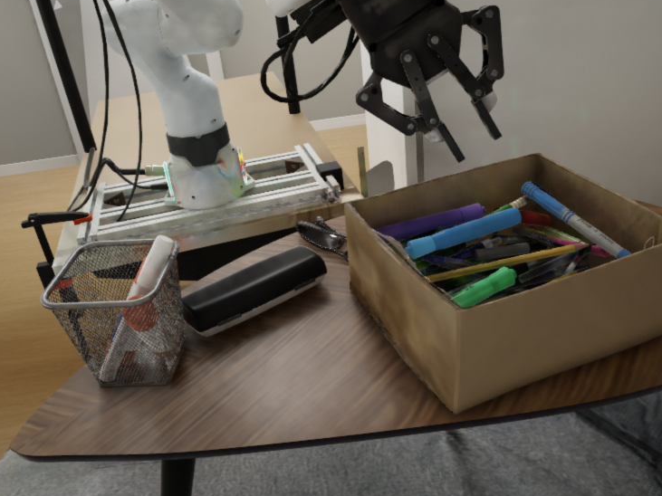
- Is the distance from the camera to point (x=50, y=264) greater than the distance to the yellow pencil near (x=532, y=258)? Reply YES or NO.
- YES
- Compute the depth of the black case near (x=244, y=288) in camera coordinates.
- 624 millimeters
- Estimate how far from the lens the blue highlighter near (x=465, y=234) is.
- 598 millimeters
